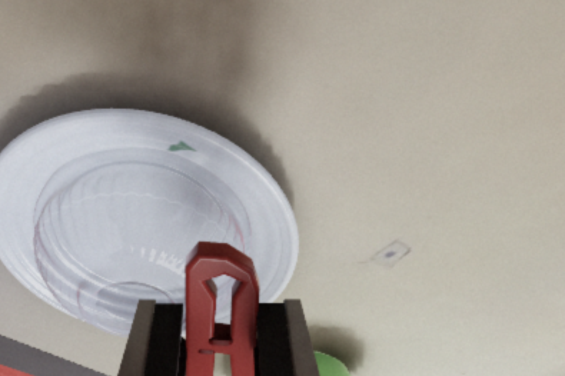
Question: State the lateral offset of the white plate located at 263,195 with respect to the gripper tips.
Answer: 0.6 in right

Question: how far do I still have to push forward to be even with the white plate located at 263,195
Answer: 2.3 in

